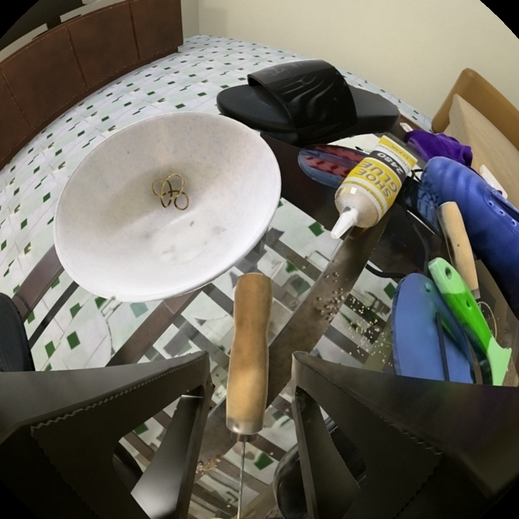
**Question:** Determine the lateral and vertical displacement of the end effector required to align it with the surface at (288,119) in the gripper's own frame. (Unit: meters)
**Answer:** In the gripper's own frame, pointing the fingers straight at the surface at (288,119) calls for a shift of 0.029 m to the right and 0.153 m up.

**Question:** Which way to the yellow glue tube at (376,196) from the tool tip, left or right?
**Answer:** I'm going with right.

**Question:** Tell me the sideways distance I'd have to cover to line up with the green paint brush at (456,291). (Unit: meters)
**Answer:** Best guess: 0.151 m to the right.

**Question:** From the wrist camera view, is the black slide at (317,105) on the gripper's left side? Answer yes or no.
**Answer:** No.

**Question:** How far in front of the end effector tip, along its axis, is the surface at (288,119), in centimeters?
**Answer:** Around 12.0 cm to go.

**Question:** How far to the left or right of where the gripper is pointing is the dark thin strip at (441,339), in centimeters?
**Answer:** That's 13.5 cm to the right.

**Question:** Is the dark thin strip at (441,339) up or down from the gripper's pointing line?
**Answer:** For pointing at the dark thin strip at (441,339), the required vertical shift in the end effector's frame is down.

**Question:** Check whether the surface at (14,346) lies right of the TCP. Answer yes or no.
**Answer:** No.

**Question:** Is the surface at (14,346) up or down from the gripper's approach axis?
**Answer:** In the gripper frame, the vertical direction toward the surface at (14,346) is down.

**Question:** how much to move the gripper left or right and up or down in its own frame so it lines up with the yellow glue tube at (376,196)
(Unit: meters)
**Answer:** Go 0.081 m to the right and 0.075 m up.

